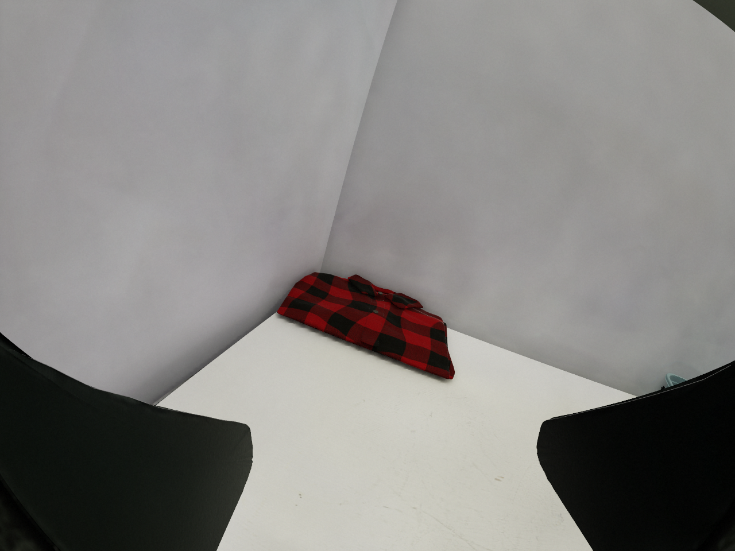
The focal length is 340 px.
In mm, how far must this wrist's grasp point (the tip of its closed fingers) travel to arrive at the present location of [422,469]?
311

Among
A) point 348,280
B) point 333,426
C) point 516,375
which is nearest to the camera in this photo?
point 333,426

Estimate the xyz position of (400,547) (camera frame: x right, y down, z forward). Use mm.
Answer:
(30, 247, 235)

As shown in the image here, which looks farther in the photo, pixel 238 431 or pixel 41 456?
pixel 238 431

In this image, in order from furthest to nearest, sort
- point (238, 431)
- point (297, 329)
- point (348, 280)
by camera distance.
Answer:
point (348, 280) > point (297, 329) > point (238, 431)

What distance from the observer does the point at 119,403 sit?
0.115 ft

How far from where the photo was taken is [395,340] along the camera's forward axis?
0.534m

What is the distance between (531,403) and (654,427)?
0.530m

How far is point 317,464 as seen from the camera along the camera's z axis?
306 mm

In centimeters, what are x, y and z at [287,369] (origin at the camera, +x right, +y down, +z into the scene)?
(-10.6, 12.6, 42.8)

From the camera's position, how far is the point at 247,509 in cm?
23.5

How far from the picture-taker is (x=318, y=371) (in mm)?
443

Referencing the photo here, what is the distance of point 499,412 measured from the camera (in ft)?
1.482

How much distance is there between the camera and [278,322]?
0.523m

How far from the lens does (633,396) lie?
56.9 cm

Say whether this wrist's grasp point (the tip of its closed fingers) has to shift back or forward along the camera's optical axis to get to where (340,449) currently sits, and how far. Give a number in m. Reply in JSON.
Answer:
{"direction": "forward", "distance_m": 0.252}

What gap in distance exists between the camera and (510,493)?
0.313 metres

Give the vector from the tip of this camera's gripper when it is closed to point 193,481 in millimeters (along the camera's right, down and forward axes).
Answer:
(-42, 1, -30)

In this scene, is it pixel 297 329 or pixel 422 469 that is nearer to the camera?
pixel 422 469

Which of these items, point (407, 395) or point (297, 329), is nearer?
point (407, 395)

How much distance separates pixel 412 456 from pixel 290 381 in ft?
0.581

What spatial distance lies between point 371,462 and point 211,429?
0.316 meters

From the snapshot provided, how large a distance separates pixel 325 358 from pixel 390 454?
178mm

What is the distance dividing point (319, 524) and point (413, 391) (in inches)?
9.72

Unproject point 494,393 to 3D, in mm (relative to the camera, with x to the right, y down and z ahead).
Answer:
(204, 190, 494)

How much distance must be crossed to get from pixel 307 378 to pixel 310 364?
3.0cm

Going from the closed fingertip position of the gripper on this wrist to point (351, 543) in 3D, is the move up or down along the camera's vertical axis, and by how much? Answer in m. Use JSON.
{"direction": "down", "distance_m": 0.197}
